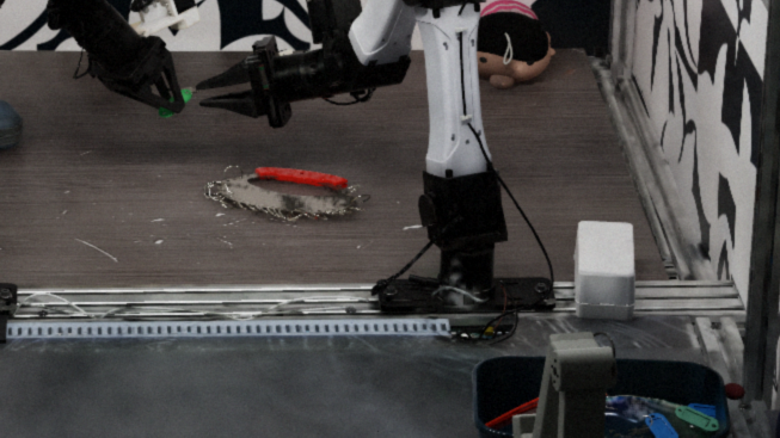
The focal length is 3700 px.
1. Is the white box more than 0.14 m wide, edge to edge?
No.
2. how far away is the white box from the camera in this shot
4.25 m or so.
